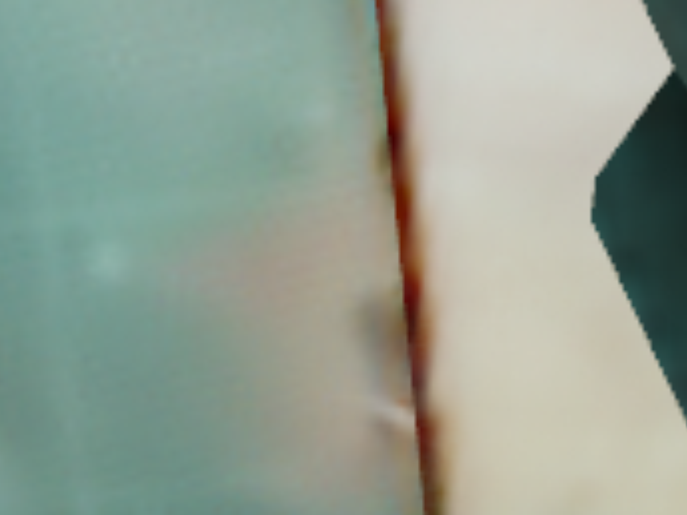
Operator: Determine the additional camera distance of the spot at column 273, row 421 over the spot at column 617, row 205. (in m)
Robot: 0.043
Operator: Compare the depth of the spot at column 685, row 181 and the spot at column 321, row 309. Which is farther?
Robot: spot at column 321, row 309
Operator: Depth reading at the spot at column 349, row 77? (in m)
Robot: 0.147
